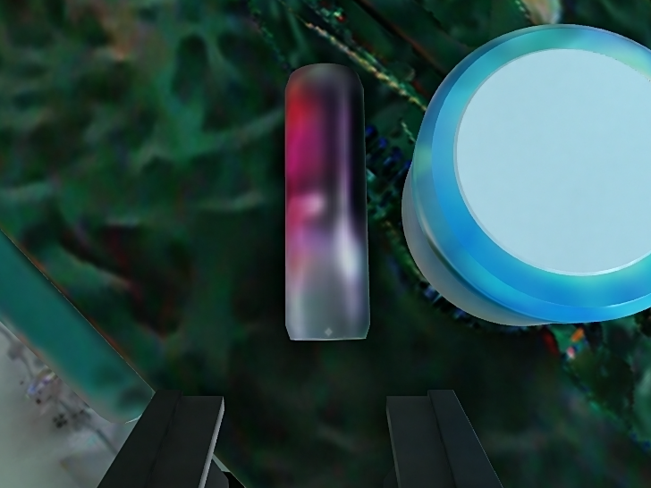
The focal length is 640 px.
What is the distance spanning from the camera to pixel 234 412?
142mm

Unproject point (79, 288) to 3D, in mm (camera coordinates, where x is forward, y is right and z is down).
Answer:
(147, -57, 10)

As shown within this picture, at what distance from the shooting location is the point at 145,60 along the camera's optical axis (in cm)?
15.8

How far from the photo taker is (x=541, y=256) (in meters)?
0.106

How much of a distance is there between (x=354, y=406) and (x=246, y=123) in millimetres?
71

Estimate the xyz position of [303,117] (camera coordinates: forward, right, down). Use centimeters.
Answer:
(13.7, -0.5, -2.7)

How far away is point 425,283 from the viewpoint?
147mm

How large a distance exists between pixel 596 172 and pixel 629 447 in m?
0.068

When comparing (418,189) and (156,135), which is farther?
(156,135)

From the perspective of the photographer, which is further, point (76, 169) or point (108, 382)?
point (108, 382)

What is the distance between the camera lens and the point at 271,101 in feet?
0.511

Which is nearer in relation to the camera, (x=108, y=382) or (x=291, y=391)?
(x=291, y=391)

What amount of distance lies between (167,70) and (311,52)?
0.036m

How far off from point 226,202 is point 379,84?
0.047 metres

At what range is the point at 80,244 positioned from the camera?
0.149m

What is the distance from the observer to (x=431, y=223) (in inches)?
4.34

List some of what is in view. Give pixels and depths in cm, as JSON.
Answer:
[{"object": "small rounded bar", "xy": [326, 181], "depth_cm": 13.3}]

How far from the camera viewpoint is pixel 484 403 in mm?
142
